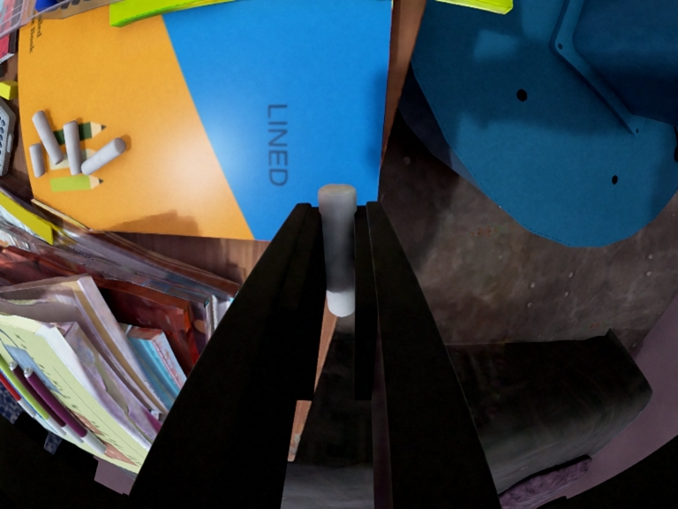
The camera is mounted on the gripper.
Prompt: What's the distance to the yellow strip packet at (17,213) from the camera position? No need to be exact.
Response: The depth of the yellow strip packet at (17,213) is 5 in.

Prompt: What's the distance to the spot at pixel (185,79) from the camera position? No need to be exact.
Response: The depth of the spot at pixel (185,79) is 4 in.

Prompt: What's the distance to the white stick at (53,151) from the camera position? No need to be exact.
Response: The depth of the white stick at (53,151) is 4 in.

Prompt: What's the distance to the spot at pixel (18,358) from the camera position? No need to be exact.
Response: The depth of the spot at pixel (18,358) is 4 in.

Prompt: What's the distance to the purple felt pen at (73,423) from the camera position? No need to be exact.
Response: The depth of the purple felt pen at (73,423) is 4 in.

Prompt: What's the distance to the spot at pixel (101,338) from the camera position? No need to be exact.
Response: The depth of the spot at pixel (101,338) is 4 in.

